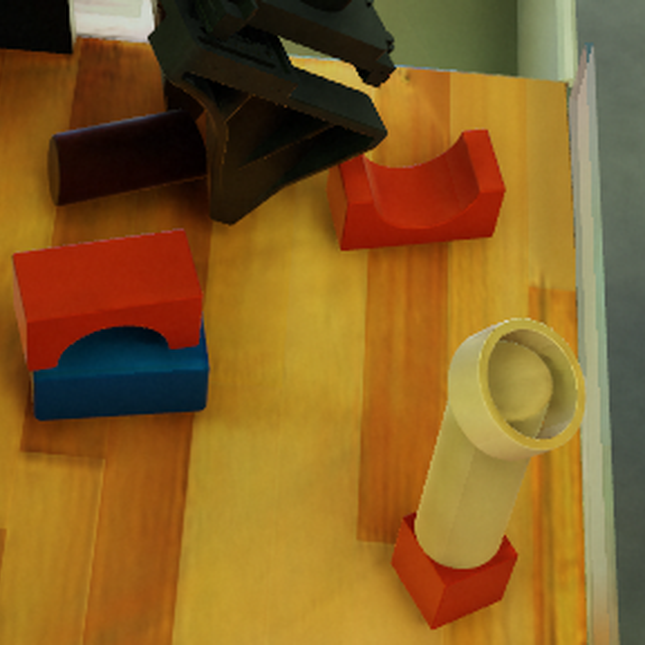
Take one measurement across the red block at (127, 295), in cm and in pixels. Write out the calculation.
True span ≈ 6.3 cm
Edge pixels: (15, 313), (199, 285)
Apparent span = √((199 - 15)² + (313 - 285)²) = 186 px
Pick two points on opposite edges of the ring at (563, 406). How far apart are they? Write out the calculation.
True span ≈ 3.9 cm
Edge pixels: (491, 327), (541, 452)
Apparent span = √((541 - 491)² + (452 - 327)²) = 135 px
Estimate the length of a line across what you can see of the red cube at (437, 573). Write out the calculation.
True span ≈ 4.0 cm
Edge pixels: (390, 563), (505, 589)
Apparent span = √((505 - 390)² + (589 - 563)²) = 118 px
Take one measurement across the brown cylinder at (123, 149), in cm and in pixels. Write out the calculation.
True span ≈ 2.7 cm
Edge pixels: (117, 120), (132, 192)
Apparent span = √((132 - 117)² + (192 - 120)²) = 74 px
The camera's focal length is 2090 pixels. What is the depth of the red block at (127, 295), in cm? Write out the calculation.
Depth = focal length · true span / apparent span = 2090 · 6.3 / 186 = 70.8 cm
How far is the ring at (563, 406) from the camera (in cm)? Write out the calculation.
Depth = focal length · true span / apparent span = 2090 · 3.9 / 135 = 60.4 cm
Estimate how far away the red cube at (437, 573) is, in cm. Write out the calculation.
Depth = focal length · true span / apparent span = 2090 · 4.0 / 118 = 70.8 cm
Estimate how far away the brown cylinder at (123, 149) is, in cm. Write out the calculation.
Depth = focal length · true span / apparent span = 2090 · 2.7 / 74 = 76.3 cm
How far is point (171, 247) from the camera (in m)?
0.71
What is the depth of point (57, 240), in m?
0.79
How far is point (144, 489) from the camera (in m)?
0.73
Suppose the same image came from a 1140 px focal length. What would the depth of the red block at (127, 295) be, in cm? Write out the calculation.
Depth = focal length · true span / apparent span = 1140 · 6.3 / 186 = 38.6 cm
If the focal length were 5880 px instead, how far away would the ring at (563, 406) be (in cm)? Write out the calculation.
Depth = focal length · true span / apparent span = 5880 · 3.9 / 135 = 169.9 cm
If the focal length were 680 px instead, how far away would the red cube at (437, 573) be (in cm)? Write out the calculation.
Depth = focal length · true span / apparent span = 680 · 4.0 / 118 = 23.1 cm
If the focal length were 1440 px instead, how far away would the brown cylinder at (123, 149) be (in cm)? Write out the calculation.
Depth = focal length · true span / apparent span = 1440 · 2.7 / 74 = 52.5 cm
